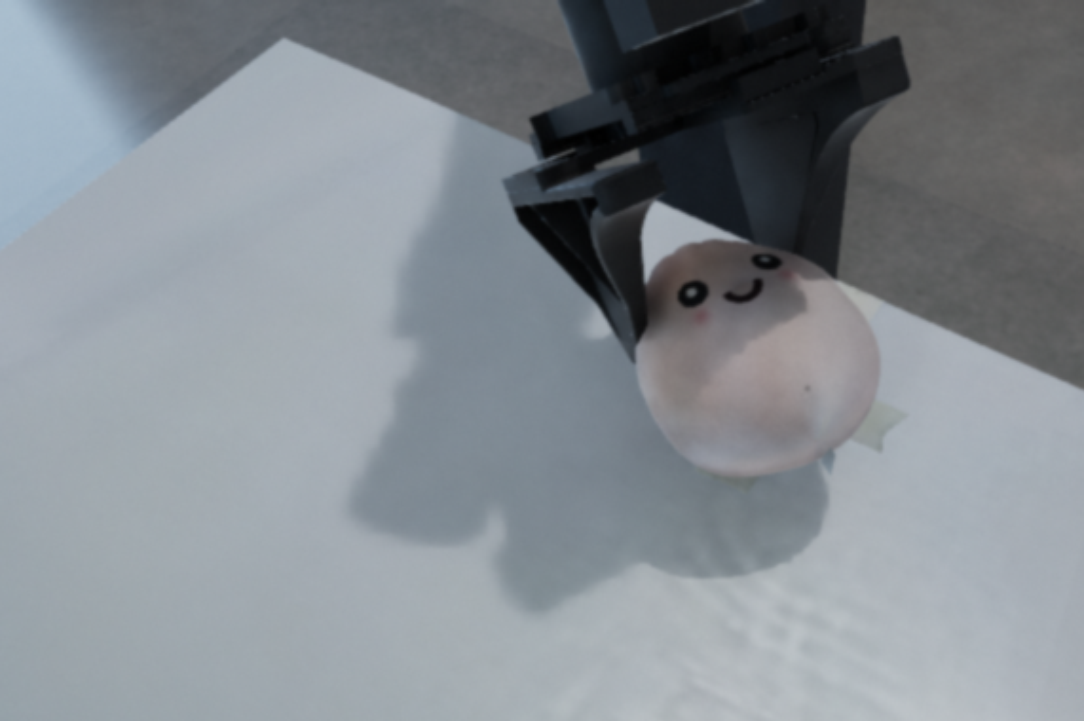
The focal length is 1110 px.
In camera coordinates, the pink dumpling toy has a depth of 39 centimetres.
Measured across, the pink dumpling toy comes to 9 centimetres.
